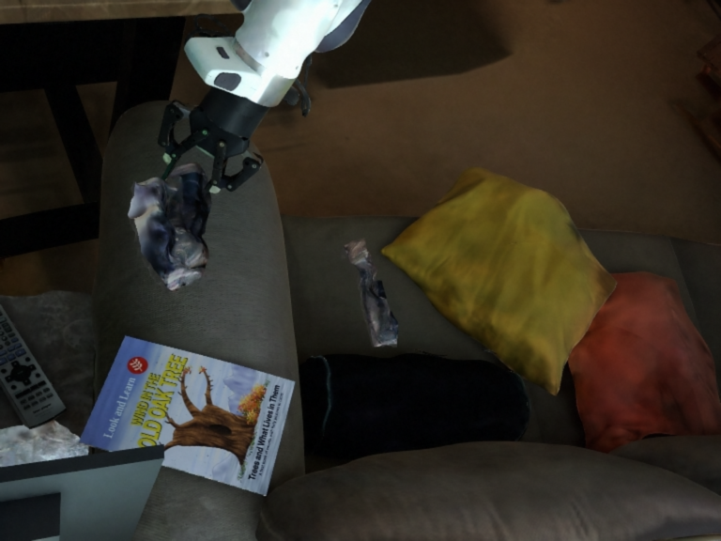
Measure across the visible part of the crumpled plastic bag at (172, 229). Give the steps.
True size ≈ 9.6 cm
Edge pixels: (135, 238), (206, 222)
Size in pixels = sqrt((206 - 135)^2 + (238 - 222)^2) = 73 px
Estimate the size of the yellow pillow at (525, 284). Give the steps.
True size ≈ 39.9 cm
Edge pixels: (442, 197), (580, 340)
Size in pixels = sqrt((580 - 442)^2 + (340 - 197)^2) = 199 px
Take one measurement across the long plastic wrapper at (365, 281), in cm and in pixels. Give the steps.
True size ≈ 21.5 cm
Edge pixels: (351, 241), (388, 345)
Size in pixels = sqrt((388 - 351)^2 + (345 - 241)^2) = 110 px
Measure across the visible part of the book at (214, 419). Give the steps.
True size ≈ 22.3 cm
Edge pixels: (102, 388), (280, 438)
Size in pixels = sqrt((280 - 102)^2 + (438 - 388)^2) = 185 px
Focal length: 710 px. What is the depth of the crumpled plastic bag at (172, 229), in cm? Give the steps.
Depth = focal length * true size / size in pixels = 710 * 9.6 / 73 = 93.4 cm
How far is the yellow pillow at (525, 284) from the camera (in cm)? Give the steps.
Depth = focal length * true size / size in pixels = 710 * 39.9 / 199 = 142.4 cm
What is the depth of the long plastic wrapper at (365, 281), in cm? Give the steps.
Depth = focal length * true size / size in pixels = 710 * 21.5 / 110 = 138.8 cm
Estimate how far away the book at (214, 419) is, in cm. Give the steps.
Depth = focal length * true size / size in pixels = 710 * 22.3 / 185 = 85.6 cm
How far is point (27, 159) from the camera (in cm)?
174.2
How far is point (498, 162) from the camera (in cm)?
239.4
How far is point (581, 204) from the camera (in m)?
2.455
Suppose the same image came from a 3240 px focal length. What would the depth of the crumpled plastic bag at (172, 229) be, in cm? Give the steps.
Depth = focal length * true size / size in pixels = 3240 * 9.6 / 73 = 426.1 cm
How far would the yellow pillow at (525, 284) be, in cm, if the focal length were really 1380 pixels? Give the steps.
Depth = focal length * true size / size in pixels = 1380 * 39.9 / 199 = 276.7 cm
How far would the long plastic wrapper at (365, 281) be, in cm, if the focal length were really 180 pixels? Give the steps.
Depth = focal length * true size / size in pixels = 180 * 21.5 / 110 = 35.2 cm
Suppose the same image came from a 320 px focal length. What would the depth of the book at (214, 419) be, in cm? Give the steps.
Depth = focal length * true size / size in pixels = 320 * 22.3 / 185 = 38.6 cm
